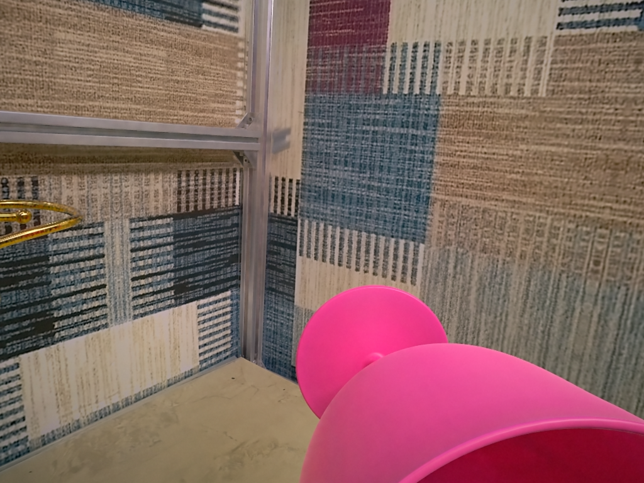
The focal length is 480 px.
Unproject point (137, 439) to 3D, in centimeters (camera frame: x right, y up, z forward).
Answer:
(-22.1, -23.8, 57.8)

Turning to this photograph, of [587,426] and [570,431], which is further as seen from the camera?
[570,431]

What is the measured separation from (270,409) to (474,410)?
2.053 ft

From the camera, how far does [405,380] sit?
0.100 meters

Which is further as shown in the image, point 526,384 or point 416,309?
point 416,309

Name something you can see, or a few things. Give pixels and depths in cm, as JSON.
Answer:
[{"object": "wine glass rack", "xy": [75, 216], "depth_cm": 19.7}]

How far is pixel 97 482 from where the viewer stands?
509mm

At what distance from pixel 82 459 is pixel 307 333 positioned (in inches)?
17.78

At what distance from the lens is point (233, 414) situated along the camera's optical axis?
64.3 centimetres

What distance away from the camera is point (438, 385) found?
0.091m

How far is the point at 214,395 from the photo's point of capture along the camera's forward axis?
26.83 inches

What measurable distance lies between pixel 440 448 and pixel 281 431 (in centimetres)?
59.0

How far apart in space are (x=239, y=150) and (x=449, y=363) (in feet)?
2.177

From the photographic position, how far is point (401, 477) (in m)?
0.068

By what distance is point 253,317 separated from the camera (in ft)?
2.670

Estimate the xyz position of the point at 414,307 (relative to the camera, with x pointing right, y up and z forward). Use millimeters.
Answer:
(44, -32, 232)

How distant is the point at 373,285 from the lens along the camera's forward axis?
9.11 inches

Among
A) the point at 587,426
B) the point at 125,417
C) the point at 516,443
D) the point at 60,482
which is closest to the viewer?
the point at 587,426
